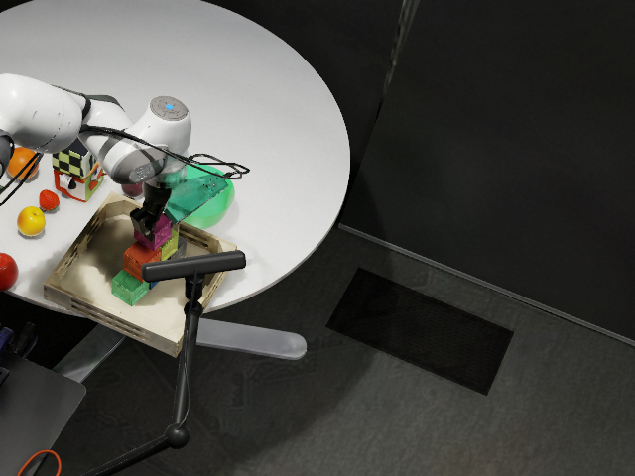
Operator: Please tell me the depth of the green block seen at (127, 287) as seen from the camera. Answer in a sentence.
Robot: That's 2.65 m.
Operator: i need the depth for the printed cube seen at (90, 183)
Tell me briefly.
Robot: About 2.81 m from the camera.
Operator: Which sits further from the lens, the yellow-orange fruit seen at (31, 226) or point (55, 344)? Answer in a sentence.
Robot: That's point (55, 344).
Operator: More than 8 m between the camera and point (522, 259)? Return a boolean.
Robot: false
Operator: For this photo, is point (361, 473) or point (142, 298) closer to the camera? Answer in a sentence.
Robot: Pretty sure it's point (142, 298).
